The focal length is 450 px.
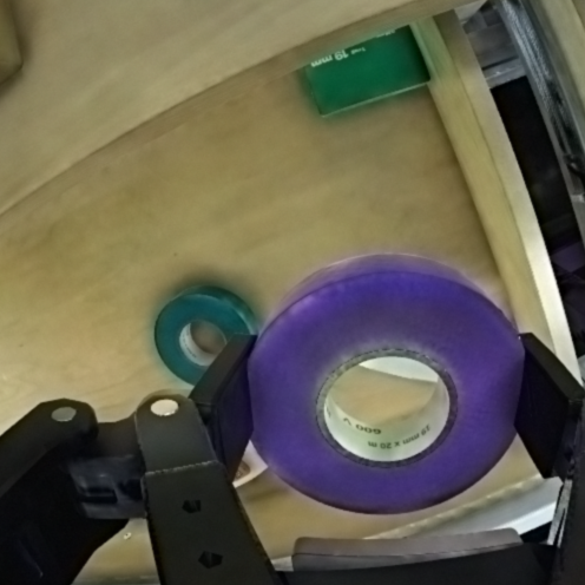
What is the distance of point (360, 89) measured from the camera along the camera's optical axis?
24.8cm

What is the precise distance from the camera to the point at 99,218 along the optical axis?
12.52 inches

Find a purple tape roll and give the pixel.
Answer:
(407, 320)

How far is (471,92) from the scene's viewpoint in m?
0.189

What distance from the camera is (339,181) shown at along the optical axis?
0.944ft

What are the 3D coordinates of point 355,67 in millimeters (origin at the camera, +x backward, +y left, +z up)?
(-244, -35, 133)

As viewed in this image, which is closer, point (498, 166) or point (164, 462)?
point (164, 462)

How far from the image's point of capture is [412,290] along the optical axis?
0.313 ft

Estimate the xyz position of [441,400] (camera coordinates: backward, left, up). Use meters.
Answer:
(-0.114, -0.038, -0.029)

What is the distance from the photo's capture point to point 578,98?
0.698 ft

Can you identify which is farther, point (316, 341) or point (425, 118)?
point (425, 118)

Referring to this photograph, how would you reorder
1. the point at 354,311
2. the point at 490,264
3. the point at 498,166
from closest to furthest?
the point at 354,311 < the point at 498,166 < the point at 490,264

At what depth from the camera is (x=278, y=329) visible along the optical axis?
0.337ft

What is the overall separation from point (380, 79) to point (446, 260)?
128mm

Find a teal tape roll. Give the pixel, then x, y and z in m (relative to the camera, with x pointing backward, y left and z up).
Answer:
[188,365], at (-0.319, 0.075, -0.053)

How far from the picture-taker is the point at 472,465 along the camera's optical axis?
10.8 cm

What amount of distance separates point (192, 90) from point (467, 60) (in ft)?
0.437

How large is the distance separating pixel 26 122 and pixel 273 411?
0.141 m

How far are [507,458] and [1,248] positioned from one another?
1.410 ft
